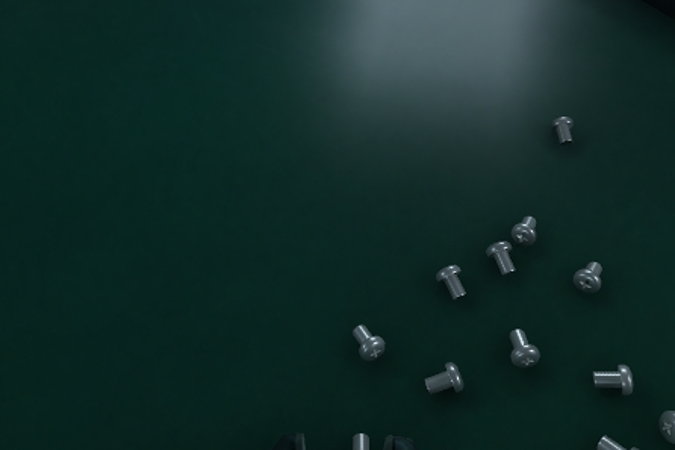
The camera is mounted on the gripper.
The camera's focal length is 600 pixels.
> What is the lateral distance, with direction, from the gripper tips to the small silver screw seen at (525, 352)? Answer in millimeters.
Should be 34 millimeters to the right.
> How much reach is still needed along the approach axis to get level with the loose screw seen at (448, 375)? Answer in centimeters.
That'd be 2.3 centimeters.
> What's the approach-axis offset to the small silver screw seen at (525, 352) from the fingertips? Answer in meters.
Approximately 0.026 meters.
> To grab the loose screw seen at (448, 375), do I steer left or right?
Hmm, right.
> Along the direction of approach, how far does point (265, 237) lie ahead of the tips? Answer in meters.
It's 0.055 meters.
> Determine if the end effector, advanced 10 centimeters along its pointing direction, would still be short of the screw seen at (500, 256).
No
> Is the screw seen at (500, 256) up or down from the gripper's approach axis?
Move the gripper up.
